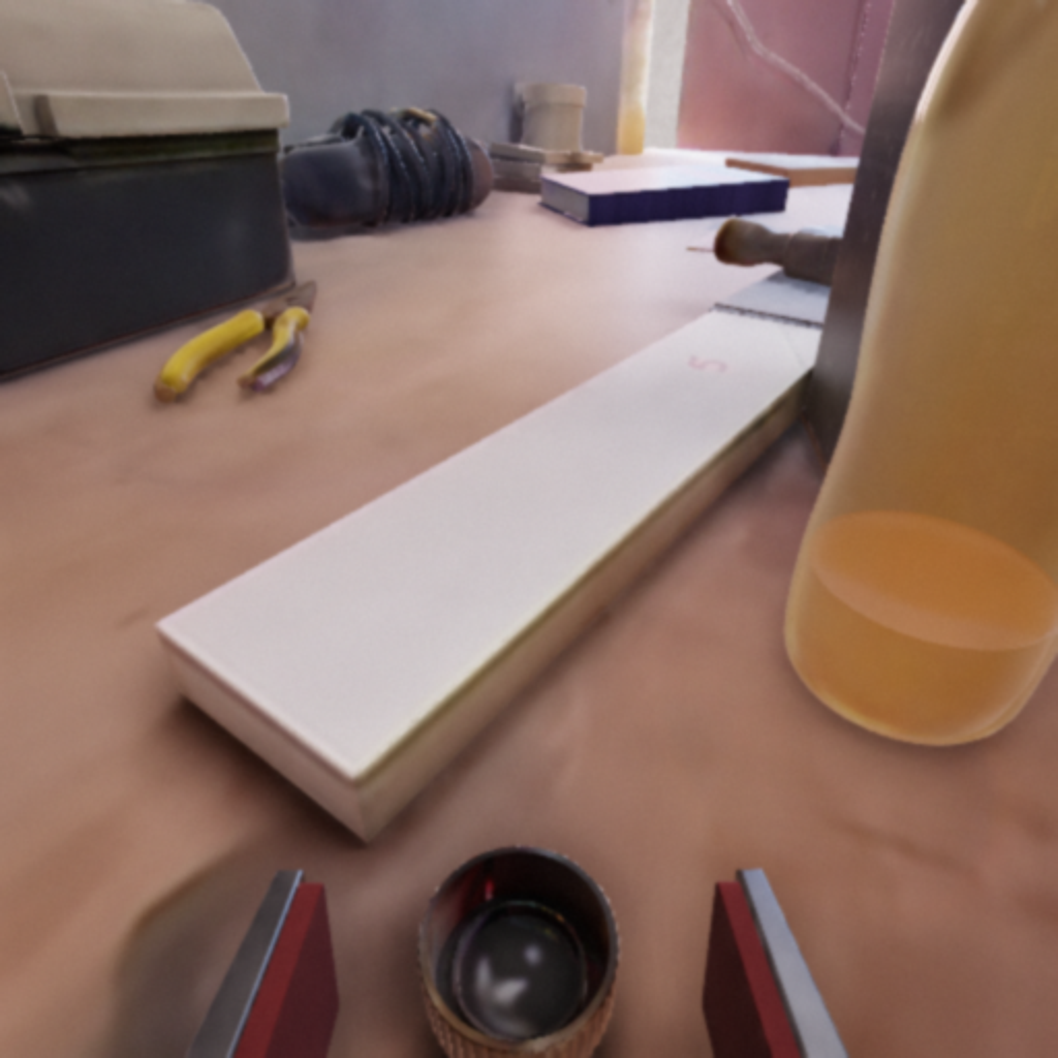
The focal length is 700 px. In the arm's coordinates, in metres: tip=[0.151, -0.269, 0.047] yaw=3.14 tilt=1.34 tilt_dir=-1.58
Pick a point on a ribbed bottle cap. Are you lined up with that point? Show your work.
Ribbed bottle cap: pixel (525, 978)
Spot straight below the gripper: (521, 1007)
Error right in the picture ≈ 0.000 m
Error up in the picture ≈ 0.004 m
Picture right, in the arm's axes = (cos(yaw), sin(yaw)) = (cos(3.14), sin(3.14)) = (-1.000, 0.002)
Picture up, in the arm's axes = (-sin(yaw), cos(yaw)) = (-0.002, -1.000)
Move = error right × picture right + error up × picture up = 0.000 × (-1.000, 0.002) + 0.004 × (-0.002, -1.000) = (0.000, -0.004) m
Target = tip + move = (0.151, -0.269) + (0.000, -0.004) = (0.151, -0.273) m
Length of the move = √(0.000² + (-0.004)²) = 0.004 m
Lined up (within 0.02 m)? 0.004 < 0.02, so yes
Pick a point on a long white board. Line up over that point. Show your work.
Long white board: pixel (449, 602)
Spot straight below the gripper: (521, 1007)
Error right in the picture ≈ -0.017 m
Error up in the picture ≈ 0.074 m
Picture right, in the arm's axes = (cos(yaw), sin(yaw)) = (cos(3.14), sin(3.14)) = (-1.000, 0.002)
Picture up, in the arm's axes = (-sin(yaw), cos(yaw)) = (-0.002, -1.000)
Move = error right × picture right + error up × picture up = -0.017 × (-1.000, 0.002) + 0.074 × (-0.002, -1.000) = (0.017, -0.074) m
Target = tip + move = (0.151, -0.269) + (0.017, -0.074) = (0.168, -0.343) m
Length of the move = √(0.017² + (-0.074)²) = 0.076 m
Lined up already (within 0.02 m)? 0.076 ≥ 0.02, so no
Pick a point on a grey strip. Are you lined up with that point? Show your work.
Grey strip: pixel (806, 298)
Spot straight below the gripper: (521, 1007)
Error right in the picture ≈ 0.143 m
Error up in the picture ≈ 0.310 m
Picture right, in the arm's axes = (cos(yaw), sin(yaw)) = (cos(3.14), sin(3.14)) = (-1.000, 0.002)
Picture up, in the arm's axes = (-sin(yaw), cos(yaw)) = (-0.002, -1.000)
Move = error right × picture right + error up × picture up = 0.143 × (-1.000, 0.002) + 0.310 × (-0.002, -1.000) = (-0.144, -0.310) m
Target = tip + move = (0.151, -0.269) + (-0.144, -0.310) = (0.007, -0.579) m
Length of the move = √((-0.144)² + (-0.310)²) = 0.342 m
Lined up (within 0.02 m)? 0.342 ≥ 0.02, so no
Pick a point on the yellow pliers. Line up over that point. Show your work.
Yellow pliers: pixel (242, 329)
Spot straight below the gripper: (521, 1007)
Error right in the picture ≈ -0.144 m
Error up in the picture ≈ 0.308 m
Picture right, in the arm's axes = (cos(yaw), sin(yaw)) = (cos(3.14), sin(3.14)) = (-1.000, 0.002)
Picture up, in the arm's axes = (-sin(yaw), cos(yaw)) = (-0.002, -1.000)
Move = error right × picture right + error up × picture up = -0.144 × (-1.000, 0.002) + 0.308 × (-0.002, -1.000) = (0.143, -0.308) m
Target = tip + move = (0.151, -0.269) + (0.143, -0.308) = (0.294, -0.577) m
Length of the move = √(0.143² + (-0.308)²) = 0.340 m
Lined up already (within 0.02 m)? 0.340 ≥ 0.02, so no
